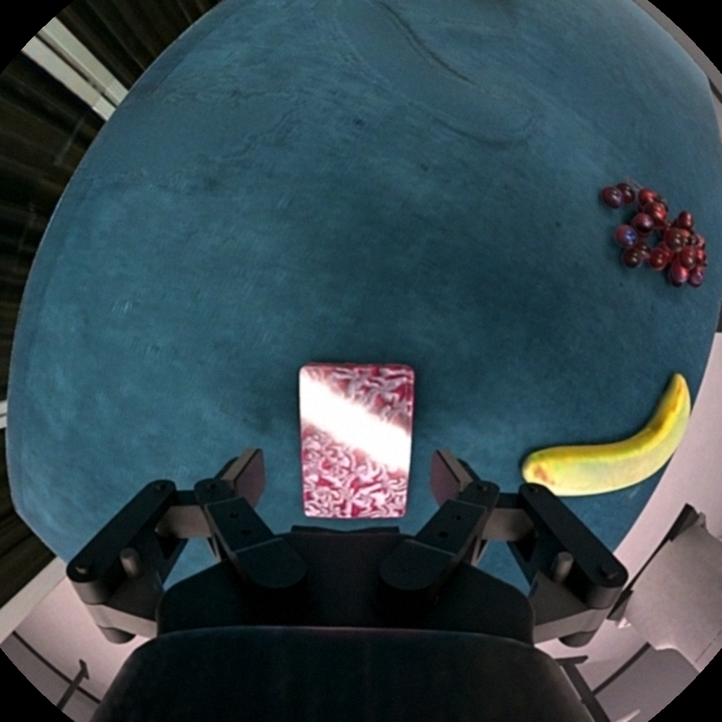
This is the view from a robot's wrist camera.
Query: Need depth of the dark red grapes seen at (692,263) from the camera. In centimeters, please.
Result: Roughly 13.6 centimeters
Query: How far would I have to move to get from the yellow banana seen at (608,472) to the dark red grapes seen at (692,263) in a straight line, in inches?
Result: Roughly 6.8 inches
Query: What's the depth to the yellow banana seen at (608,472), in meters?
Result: Roughly 0.163 meters
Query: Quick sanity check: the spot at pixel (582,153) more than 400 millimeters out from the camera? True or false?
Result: False
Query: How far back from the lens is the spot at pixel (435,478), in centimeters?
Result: Roughly 13.7 centimeters
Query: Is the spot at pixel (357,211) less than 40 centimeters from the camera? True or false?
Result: True
